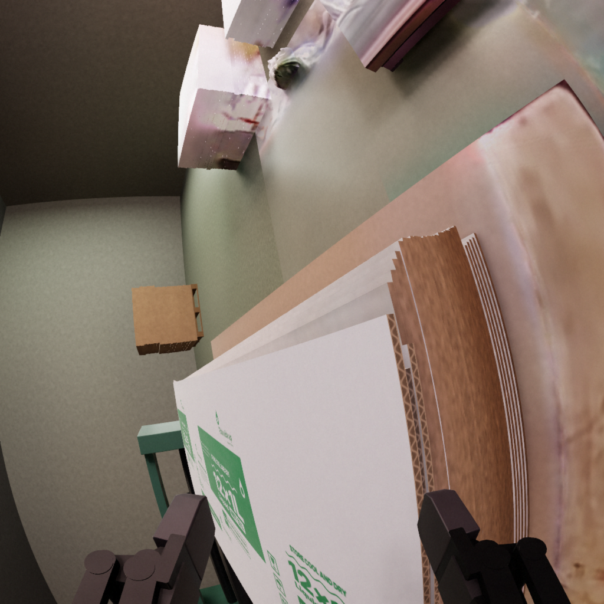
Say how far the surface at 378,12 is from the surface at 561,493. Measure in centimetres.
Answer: 178.9cm
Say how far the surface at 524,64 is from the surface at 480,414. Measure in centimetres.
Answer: 123.1cm
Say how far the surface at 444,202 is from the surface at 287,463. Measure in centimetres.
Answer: 31.3cm
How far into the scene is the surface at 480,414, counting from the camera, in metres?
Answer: 0.181m
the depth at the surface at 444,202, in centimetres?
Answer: 32.0cm
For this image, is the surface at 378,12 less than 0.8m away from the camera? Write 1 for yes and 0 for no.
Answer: 0
